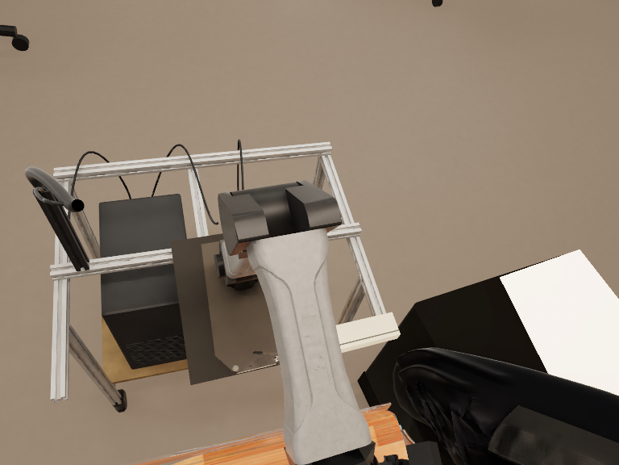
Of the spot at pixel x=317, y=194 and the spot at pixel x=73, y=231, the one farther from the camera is the spot at pixel x=73, y=231.
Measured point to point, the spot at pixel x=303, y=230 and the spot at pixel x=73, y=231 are 46.2 cm apart.
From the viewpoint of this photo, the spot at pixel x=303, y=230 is 42.5 cm away.
